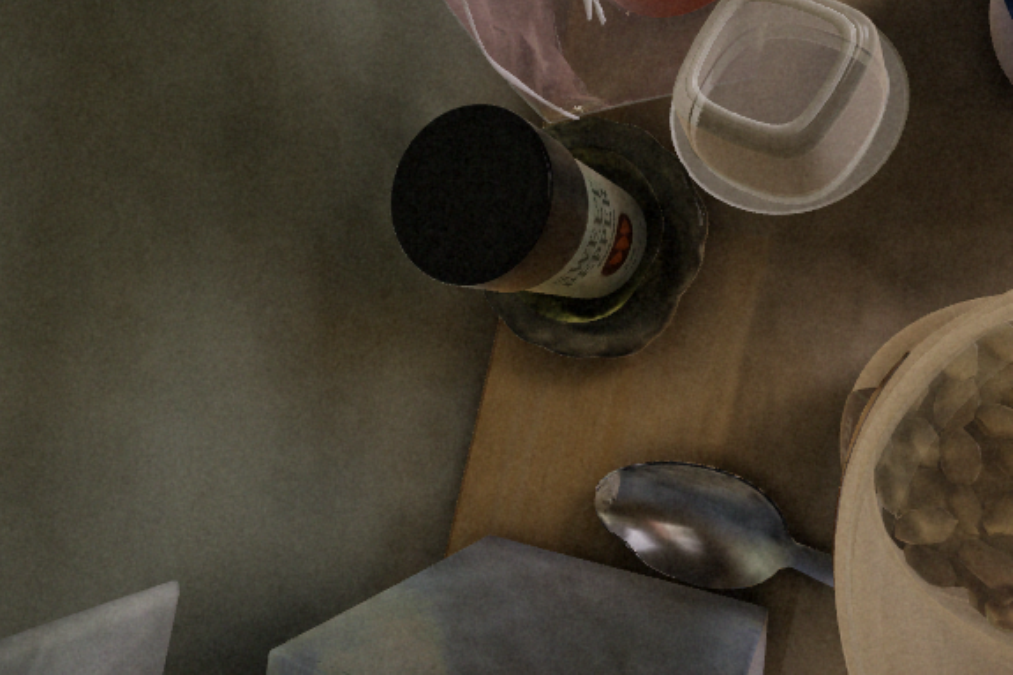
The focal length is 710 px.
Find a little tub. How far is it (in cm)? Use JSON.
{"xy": [827, 113], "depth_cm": 20.2}
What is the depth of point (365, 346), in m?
0.249
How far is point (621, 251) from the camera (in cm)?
24.1
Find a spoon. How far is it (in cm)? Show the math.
Pixel: (642, 504)
Edge pixels: (714, 467), (714, 588)
Apparent size = 588 − 467 = 121 px
Physical size ≈ 4.2 cm
Distance from the camera = focal length × physical size ÷ apparent size = 710 × 4.2 ÷ 121 = 24.6 cm
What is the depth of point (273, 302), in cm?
20.7
